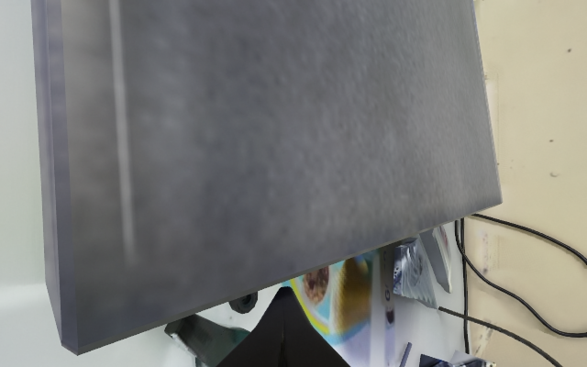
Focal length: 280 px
range to pixel x=437, y=249 from gripper tips (millimeters): 315
range to the long dark cable at x=513, y=335 from gripper tips (millimeters): 339
range to pixel x=395, y=100 from gripper tips (millimeters): 112
range to the grey angular slab at x=415, y=267 from gripper tips (millimeters): 262
range to pixel x=420, y=274 from gripper tips (millimeters): 272
